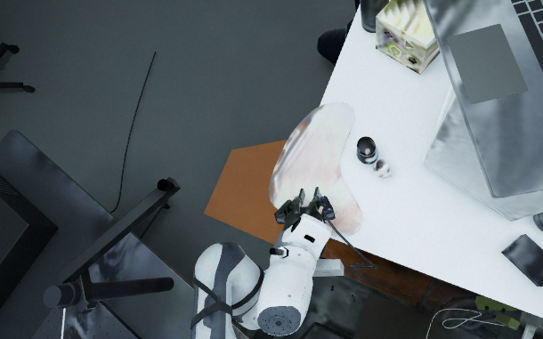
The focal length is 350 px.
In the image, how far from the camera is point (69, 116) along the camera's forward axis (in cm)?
209.7

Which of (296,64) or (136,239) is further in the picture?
(296,64)

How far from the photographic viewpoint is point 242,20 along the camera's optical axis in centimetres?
195.4

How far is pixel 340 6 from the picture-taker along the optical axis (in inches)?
71.26

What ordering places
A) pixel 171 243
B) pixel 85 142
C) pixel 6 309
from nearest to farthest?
pixel 6 309 → pixel 171 243 → pixel 85 142

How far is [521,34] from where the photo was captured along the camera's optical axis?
46.9 cm

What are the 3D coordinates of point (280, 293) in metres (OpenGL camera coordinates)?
(0.016, -0.198, -0.570)

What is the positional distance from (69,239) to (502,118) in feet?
3.29

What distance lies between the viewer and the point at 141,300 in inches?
33.88

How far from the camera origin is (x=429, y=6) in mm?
517

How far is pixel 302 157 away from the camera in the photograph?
947 mm

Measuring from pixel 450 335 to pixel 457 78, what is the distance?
1185mm

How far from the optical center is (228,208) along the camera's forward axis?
5.473 feet

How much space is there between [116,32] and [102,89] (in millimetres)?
379

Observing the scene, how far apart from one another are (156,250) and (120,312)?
0.88 metres

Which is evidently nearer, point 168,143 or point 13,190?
point 13,190

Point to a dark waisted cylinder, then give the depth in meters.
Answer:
[368,149], 0.841 meters

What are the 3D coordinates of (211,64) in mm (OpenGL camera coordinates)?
(-323, 568, -1930)
